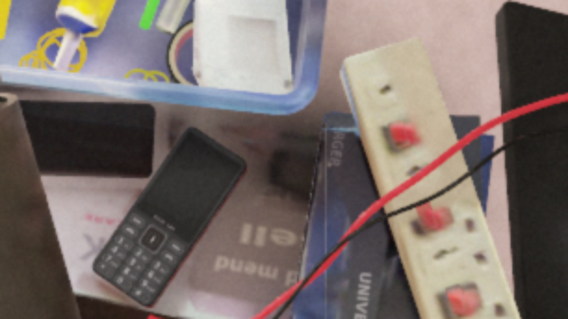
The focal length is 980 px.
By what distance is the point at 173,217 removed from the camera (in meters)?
0.616

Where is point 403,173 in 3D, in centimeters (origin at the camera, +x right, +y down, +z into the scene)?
(6.9, 0.8, 57.8)

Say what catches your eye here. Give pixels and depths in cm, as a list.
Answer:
- white carton (255, 6): 63.5 cm
- keypad phone (143, 240): 61.2 cm

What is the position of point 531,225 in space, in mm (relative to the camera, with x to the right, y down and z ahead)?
(149, 40, 604)

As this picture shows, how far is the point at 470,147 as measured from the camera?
0.613 metres

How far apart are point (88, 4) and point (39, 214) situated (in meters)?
0.331

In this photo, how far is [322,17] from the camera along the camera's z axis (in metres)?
0.596

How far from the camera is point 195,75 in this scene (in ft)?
2.014

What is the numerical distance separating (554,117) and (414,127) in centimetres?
9.6

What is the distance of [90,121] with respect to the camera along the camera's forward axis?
0.634 meters

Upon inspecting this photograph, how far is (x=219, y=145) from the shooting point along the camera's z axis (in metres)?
0.626

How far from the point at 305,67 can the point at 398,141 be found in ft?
0.232

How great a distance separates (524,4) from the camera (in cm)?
63.4

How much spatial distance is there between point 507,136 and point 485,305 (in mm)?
121

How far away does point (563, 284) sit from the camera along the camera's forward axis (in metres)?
0.597
